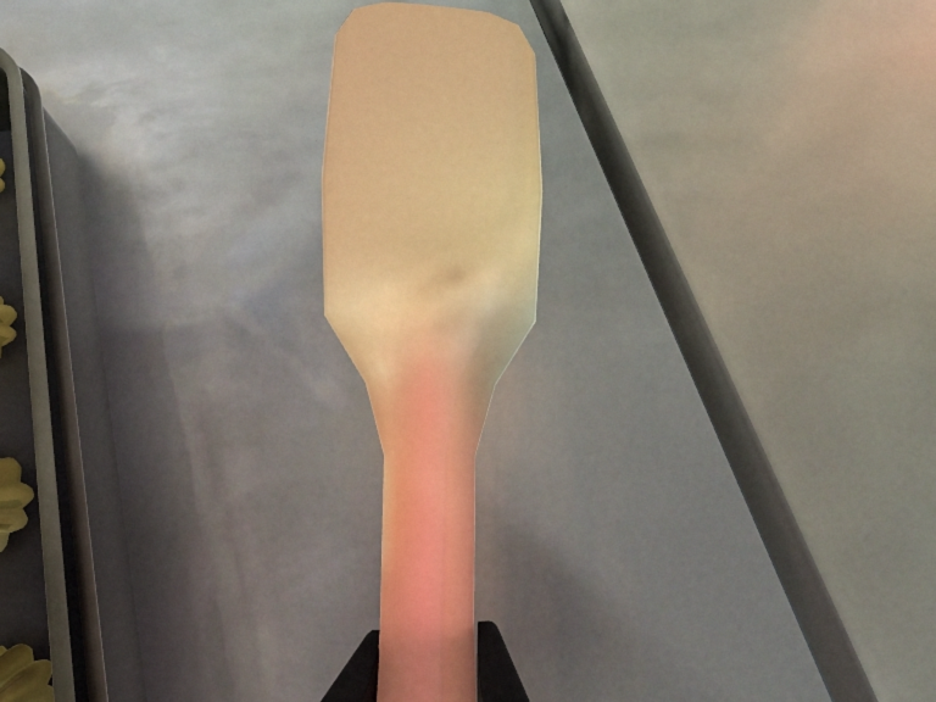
**the black baking tray at pixel x=93, y=555 less than 8 cm from the end effector fingertips
Write 1 for yes and 0 for no.**
0

